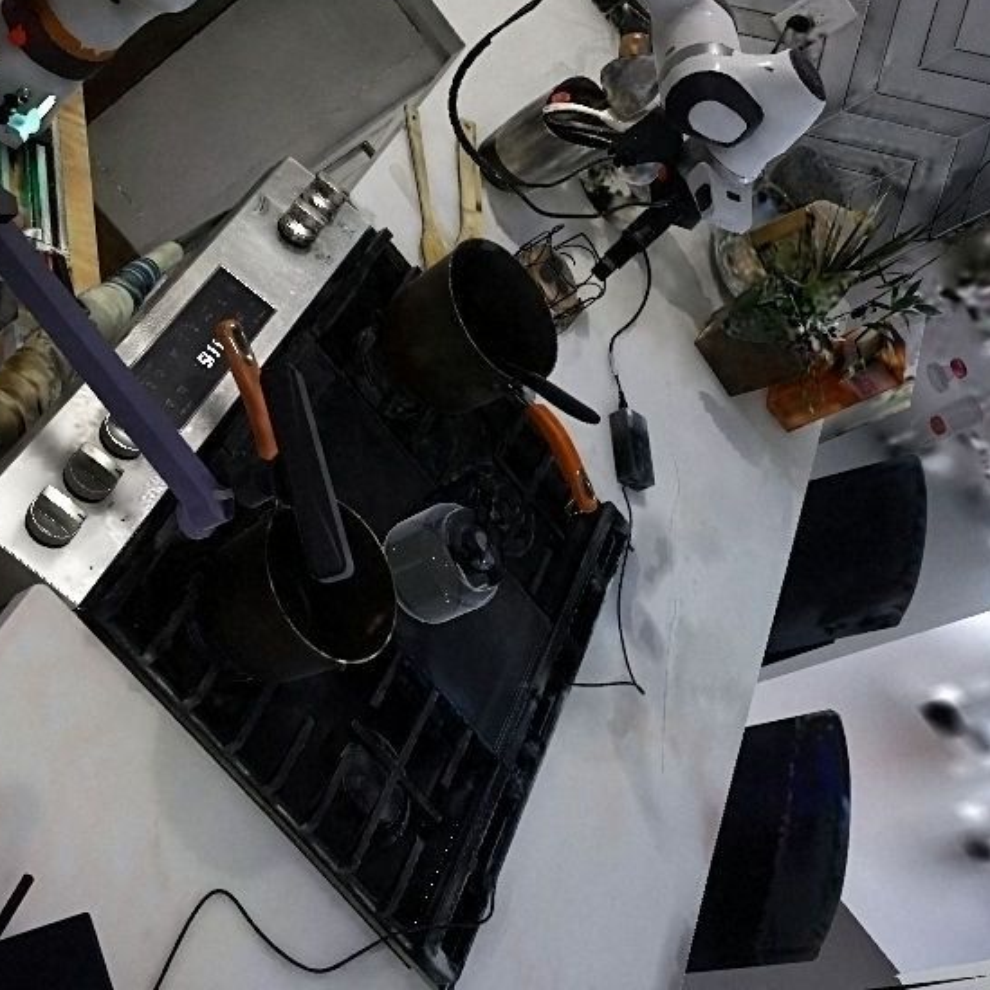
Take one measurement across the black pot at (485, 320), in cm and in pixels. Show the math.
True span ≈ 32.7 cm
Edges: (422, 272), (594, 492)
Span in pixels = √((594 − 422)² + (492 − 272)²) = 279 px
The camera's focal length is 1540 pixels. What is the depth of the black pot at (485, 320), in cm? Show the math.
Depth = focal length × true span ÷ span in pixels = 1540 × 32.7 ÷ 279 = 180.5 cm
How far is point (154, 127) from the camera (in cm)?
265.9
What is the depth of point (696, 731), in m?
2.08
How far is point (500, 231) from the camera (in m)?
2.20
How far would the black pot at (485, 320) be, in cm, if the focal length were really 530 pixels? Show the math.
Depth = focal length × true span ÷ span in pixels = 530 × 32.7 ÷ 279 = 62.1 cm
